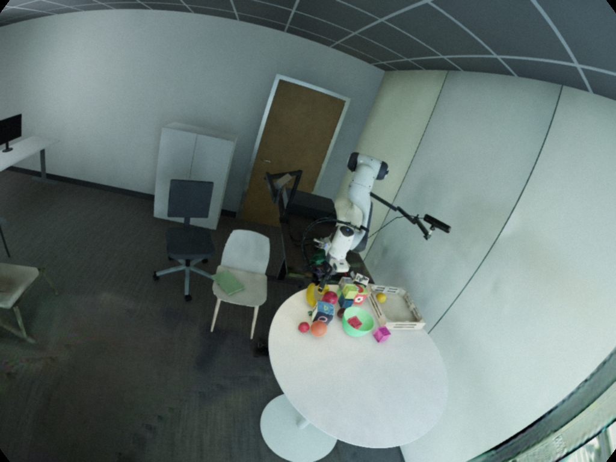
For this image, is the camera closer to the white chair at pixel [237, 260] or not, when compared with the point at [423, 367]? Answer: No.
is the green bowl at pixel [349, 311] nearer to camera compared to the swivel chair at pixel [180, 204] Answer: Yes.
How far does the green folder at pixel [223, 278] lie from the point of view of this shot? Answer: Around 2.04 metres.
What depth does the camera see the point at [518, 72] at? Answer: Around 1.09 metres.
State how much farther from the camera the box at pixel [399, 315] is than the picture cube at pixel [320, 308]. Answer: Around 0.24 metres.
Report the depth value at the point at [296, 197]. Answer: Around 2.25 metres.
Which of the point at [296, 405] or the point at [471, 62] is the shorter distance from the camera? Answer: The point at [296, 405].
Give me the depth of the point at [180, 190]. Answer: Around 2.18 metres.
